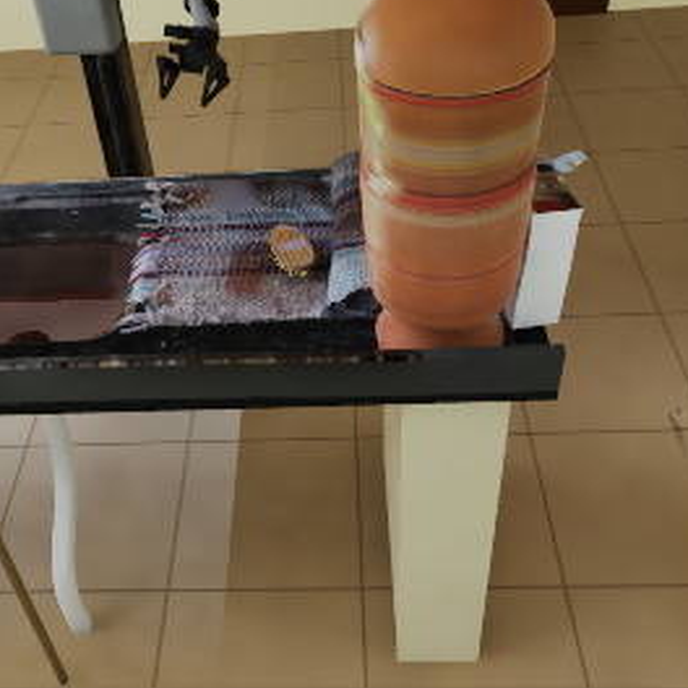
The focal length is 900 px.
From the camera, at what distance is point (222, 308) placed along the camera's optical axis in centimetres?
147.4

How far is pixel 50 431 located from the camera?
1.788m

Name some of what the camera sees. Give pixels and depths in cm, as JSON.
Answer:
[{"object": "large terracotta water filter", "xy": [480, 181], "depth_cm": 109.1}, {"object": "clay lid", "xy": [452, 3], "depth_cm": 99.0}]

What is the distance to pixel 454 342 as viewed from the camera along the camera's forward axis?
4.312ft

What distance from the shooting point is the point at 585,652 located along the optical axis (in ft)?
6.220

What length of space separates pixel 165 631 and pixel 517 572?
0.777m

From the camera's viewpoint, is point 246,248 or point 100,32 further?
point 100,32

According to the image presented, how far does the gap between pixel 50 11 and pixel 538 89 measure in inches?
51.08

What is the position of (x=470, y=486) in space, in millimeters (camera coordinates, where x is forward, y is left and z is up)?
(1491, -202, -229)

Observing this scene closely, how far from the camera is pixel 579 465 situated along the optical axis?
7.368 feet

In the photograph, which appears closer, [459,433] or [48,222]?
[459,433]

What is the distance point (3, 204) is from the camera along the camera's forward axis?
1.718 meters

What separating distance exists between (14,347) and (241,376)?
1.340 feet

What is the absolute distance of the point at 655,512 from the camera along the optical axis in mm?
2143

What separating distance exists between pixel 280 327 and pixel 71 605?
2.730 feet

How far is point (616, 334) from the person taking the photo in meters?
2.576

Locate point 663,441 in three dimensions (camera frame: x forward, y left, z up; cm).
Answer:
(229.3, -77.6, -23.7)

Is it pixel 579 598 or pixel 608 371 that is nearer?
pixel 579 598
